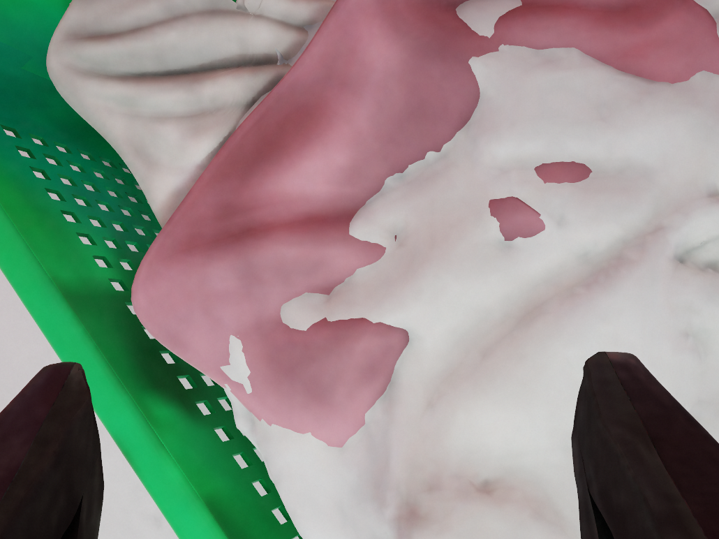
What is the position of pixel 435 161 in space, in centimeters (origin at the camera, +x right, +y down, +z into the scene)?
(2.0, -2.8, 26.7)

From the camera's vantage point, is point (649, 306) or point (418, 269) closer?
point (649, 306)

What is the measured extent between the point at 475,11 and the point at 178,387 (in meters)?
0.148

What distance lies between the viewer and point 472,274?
0.246m

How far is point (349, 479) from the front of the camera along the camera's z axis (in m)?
0.261

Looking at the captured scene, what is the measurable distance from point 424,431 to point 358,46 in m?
0.101

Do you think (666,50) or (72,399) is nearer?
(72,399)

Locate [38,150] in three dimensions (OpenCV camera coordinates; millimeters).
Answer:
(-118, -44, 367)

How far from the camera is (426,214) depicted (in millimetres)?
260

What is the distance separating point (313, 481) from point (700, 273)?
112 mm

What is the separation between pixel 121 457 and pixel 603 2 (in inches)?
10.20

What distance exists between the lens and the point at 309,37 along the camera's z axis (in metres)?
0.314

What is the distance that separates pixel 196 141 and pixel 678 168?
0.478ft

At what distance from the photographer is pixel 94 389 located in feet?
0.991

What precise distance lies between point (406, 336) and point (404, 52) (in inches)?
2.85

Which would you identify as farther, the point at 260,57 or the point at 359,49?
the point at 260,57

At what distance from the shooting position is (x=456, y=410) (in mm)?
239

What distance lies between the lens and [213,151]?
31.0cm

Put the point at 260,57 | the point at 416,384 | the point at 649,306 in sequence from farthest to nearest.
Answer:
the point at 260,57 → the point at 416,384 → the point at 649,306

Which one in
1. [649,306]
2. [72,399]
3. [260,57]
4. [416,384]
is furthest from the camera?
[260,57]

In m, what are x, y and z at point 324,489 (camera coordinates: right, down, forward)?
(-0.009, 0.059, 0.267)

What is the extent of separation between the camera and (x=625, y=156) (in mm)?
247

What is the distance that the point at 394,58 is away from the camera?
259 millimetres
